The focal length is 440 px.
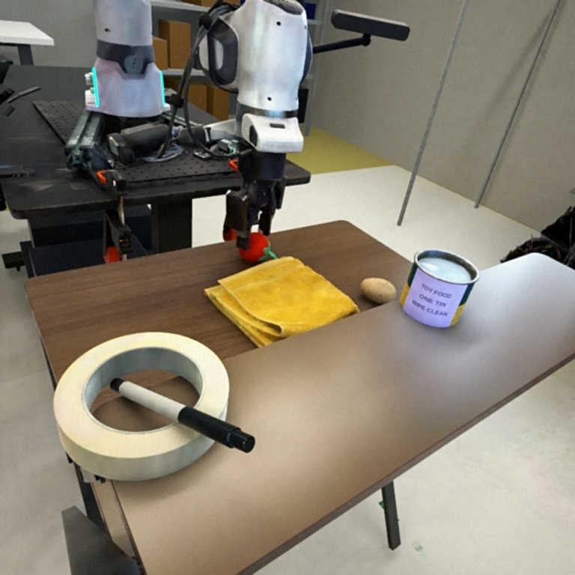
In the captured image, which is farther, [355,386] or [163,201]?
[163,201]

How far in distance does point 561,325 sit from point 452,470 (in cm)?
96.6

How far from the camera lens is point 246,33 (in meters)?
0.561

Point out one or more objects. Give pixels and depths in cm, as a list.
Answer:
- corn can (436,305): 43.6 cm
- cream masking tape roll (147,354): 33.5 cm
- marker pen (143,399): 29.7 cm

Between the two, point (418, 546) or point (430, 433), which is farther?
point (418, 546)

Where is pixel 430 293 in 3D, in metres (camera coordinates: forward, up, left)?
(0.433, -0.006, -0.141)

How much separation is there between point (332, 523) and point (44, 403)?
2.955 ft

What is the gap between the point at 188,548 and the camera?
0.797 ft

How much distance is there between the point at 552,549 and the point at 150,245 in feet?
5.391

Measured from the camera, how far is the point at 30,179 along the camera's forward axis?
0.770 m

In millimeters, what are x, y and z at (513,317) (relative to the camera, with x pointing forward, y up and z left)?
(488, -33, -253)

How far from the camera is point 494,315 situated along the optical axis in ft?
1.589

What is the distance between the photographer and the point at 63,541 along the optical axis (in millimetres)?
1001

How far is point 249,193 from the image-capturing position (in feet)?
2.171

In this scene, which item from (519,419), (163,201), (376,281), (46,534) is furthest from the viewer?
(519,419)

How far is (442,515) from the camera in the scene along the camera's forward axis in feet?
3.846

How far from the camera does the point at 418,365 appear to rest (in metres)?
0.397

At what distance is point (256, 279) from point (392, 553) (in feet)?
2.737
